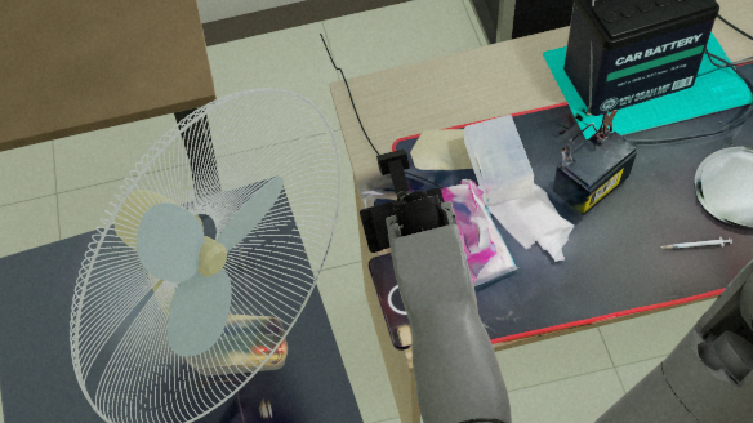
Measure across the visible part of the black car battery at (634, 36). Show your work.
Physical size ~ 26.2 cm
Opposite edges: (564, 58), (718, 12)
Size in pixels = sqrt((718 - 564)**2 + (58 - 12)**2) = 161 px
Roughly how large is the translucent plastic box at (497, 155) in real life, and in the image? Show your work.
Physical size ~ 14.4 cm
Opposite edges: (486, 121), (512, 199)
Size in pixels = sqrt((512 - 486)**2 + (199 - 121)**2) = 82 px
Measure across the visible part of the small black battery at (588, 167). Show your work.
Physical size ~ 13.9 cm
Opposite edges: (557, 194), (624, 138)
Size in pixels = sqrt((624 - 557)**2 + (194 - 138)**2) = 87 px
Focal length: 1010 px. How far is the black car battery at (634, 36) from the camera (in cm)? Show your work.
Distance from the camera = focal length * physical size / size in pixels = 1010 * 26.2 / 161 = 164.4 cm
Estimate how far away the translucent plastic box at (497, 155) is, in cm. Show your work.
Distance from the camera = focal length * physical size / size in pixels = 1010 * 14.4 / 82 = 177.4 cm
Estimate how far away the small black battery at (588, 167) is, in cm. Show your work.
Distance from the camera = focal length * physical size / size in pixels = 1010 * 13.9 / 87 = 161.4 cm
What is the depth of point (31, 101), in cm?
201.2
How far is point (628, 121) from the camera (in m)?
1.728
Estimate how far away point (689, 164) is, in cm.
167.1
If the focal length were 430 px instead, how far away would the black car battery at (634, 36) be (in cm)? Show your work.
Distance from the camera = focal length * physical size / size in pixels = 430 * 26.2 / 161 = 70.0 cm
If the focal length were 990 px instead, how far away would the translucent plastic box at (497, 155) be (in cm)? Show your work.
Distance from the camera = focal length * physical size / size in pixels = 990 * 14.4 / 82 = 173.9 cm
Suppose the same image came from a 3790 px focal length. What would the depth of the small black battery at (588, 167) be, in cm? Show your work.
Distance from the camera = focal length * physical size / size in pixels = 3790 * 13.9 / 87 = 605.5 cm
